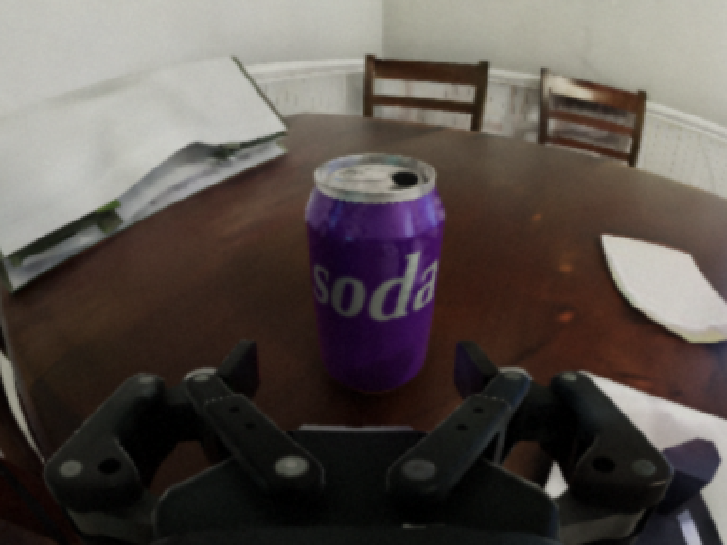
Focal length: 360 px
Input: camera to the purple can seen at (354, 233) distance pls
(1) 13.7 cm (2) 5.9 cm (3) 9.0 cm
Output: (1) 13.7 cm
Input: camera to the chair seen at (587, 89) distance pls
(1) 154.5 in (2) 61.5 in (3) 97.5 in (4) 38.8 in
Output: (4) 38.8 in
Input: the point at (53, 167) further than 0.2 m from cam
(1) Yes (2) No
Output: (1) Yes
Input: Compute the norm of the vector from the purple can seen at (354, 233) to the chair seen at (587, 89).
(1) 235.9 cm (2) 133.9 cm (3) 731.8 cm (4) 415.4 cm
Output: (2) 133.9 cm
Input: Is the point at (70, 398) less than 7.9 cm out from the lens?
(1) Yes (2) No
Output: (2) No
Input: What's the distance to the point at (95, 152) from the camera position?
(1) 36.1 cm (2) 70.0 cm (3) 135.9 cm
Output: (1) 36.1 cm
